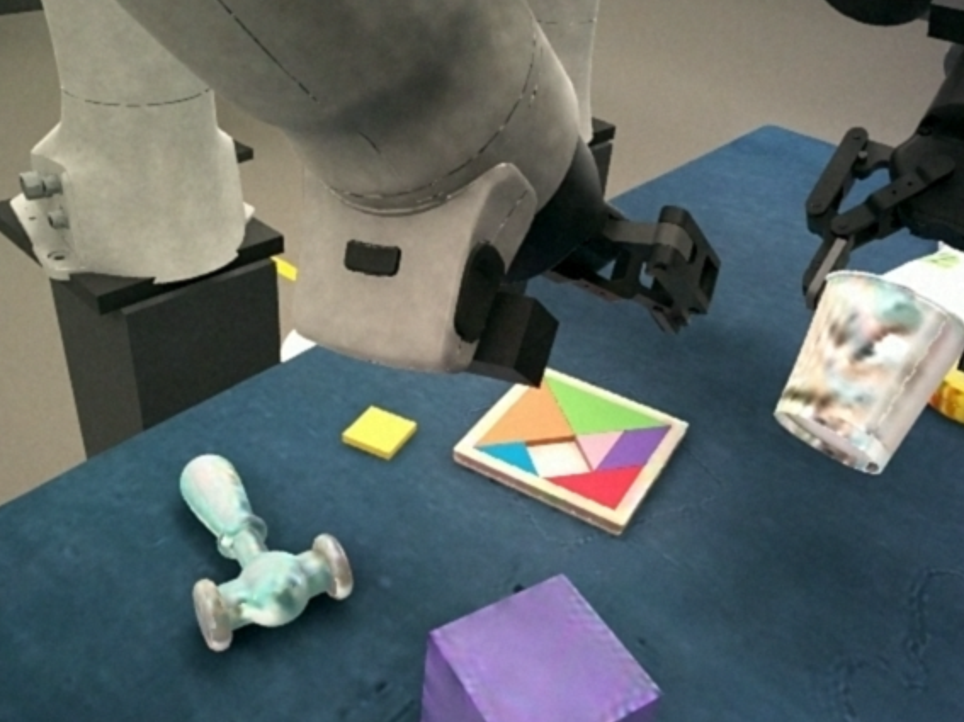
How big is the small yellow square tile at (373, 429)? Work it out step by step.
Actual size ~ 3.6 cm
Endpoints: (355, 422), (404, 442)
Size in pixels = sqrt((404 - 355)**2 + (442 - 422)**2) = 53 px
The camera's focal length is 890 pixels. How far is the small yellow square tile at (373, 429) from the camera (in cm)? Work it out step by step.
Depth = focal length * actual size / size in pixels = 890 * 3.6 / 53 = 60.5 cm
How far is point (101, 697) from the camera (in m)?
0.413
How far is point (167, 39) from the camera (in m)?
0.212
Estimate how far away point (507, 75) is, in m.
0.257
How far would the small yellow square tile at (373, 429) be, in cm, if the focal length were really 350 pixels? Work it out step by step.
Depth = focal length * actual size / size in pixels = 350 * 3.6 / 53 = 23.8 cm
